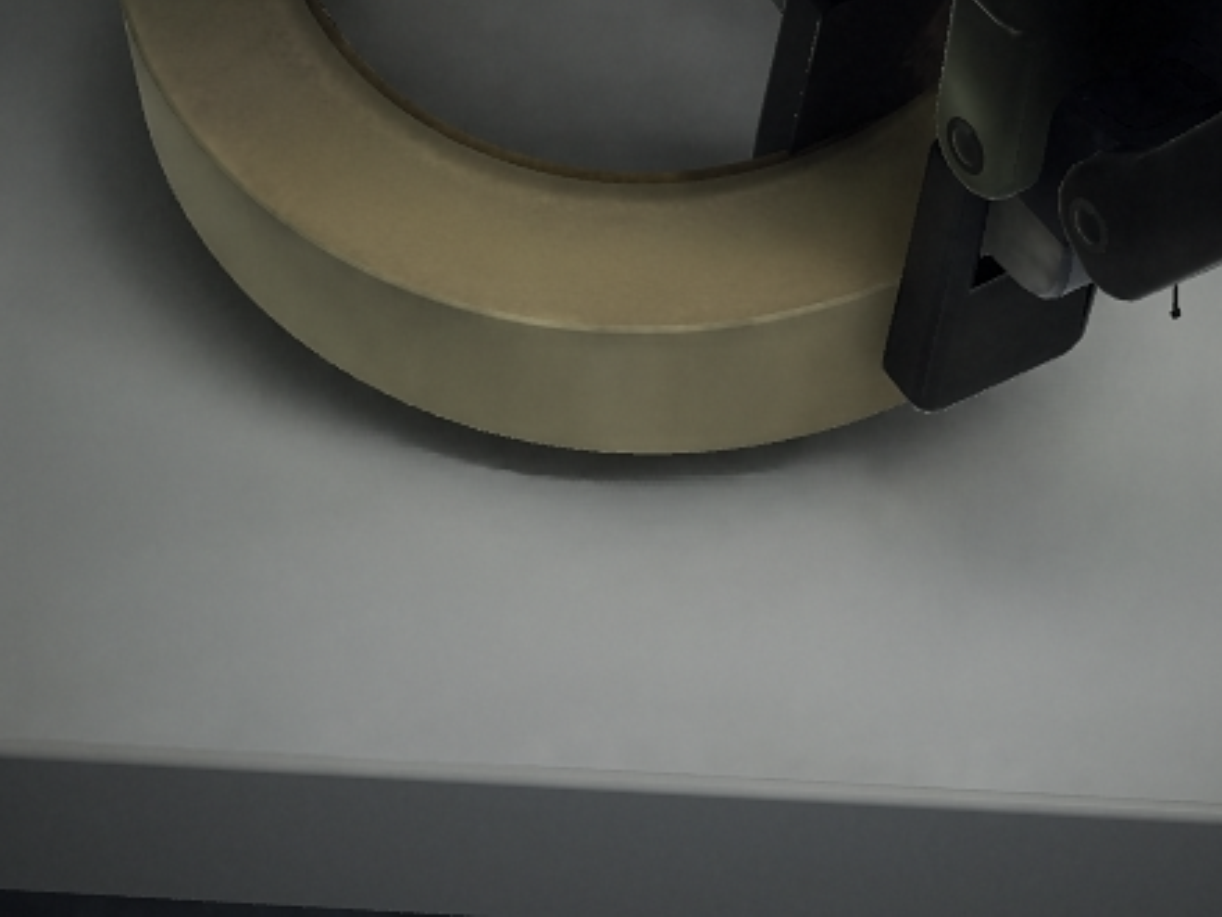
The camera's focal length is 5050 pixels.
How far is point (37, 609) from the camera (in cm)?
52.3
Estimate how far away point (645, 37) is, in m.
0.561
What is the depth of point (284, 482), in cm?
53.0
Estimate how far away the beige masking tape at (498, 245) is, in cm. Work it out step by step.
True size ≈ 8.6 cm
Edges: (125, 21), (888, 327)
Size in pixels = √((888 − 125)² + (327 − 21)²) = 822 px
Depth = focal length × true size / size in pixels = 5050 × 8.6 / 822 = 52.8 cm
